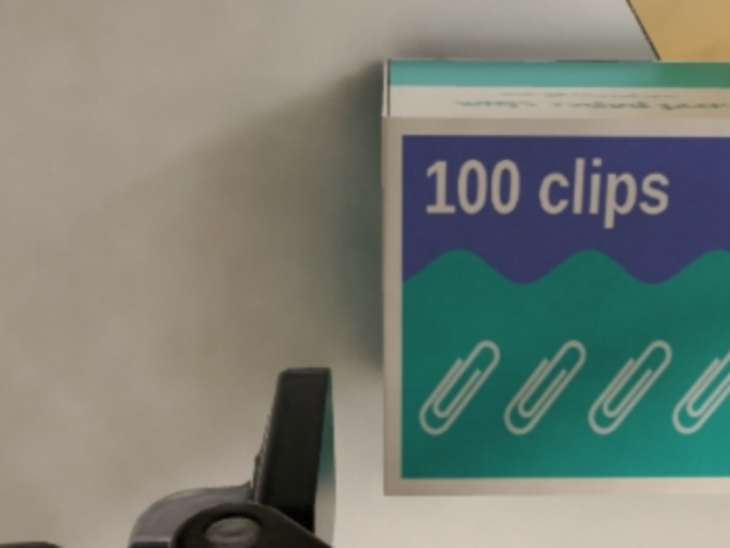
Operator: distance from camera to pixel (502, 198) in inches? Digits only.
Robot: 7.8
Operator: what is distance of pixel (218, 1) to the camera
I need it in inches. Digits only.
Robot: 9.7
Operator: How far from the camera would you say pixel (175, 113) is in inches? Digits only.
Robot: 10.0
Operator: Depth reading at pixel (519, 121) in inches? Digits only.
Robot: 7.6
